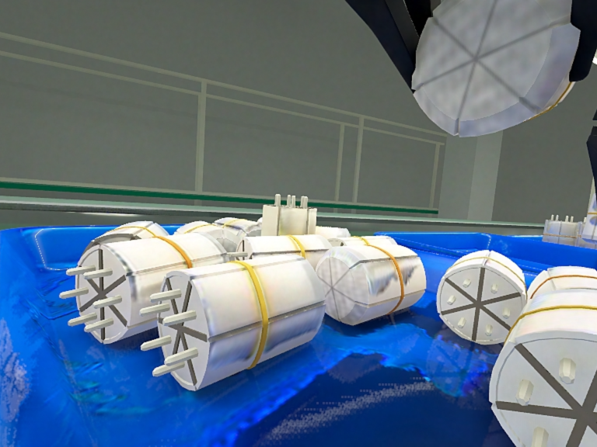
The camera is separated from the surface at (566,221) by 41 cm.
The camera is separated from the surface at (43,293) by 18 cm.
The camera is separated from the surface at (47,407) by 7 cm.
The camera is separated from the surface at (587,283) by 11 cm.
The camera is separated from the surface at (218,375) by 9 cm.
